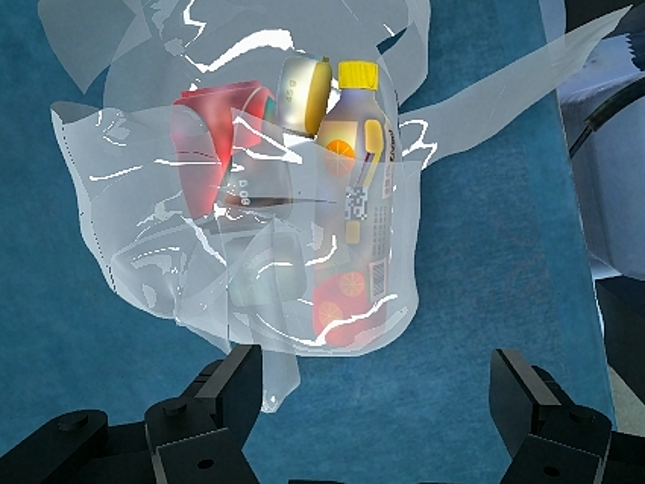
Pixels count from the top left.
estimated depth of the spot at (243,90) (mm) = 350
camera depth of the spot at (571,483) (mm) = 68
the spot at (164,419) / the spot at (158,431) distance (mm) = 5
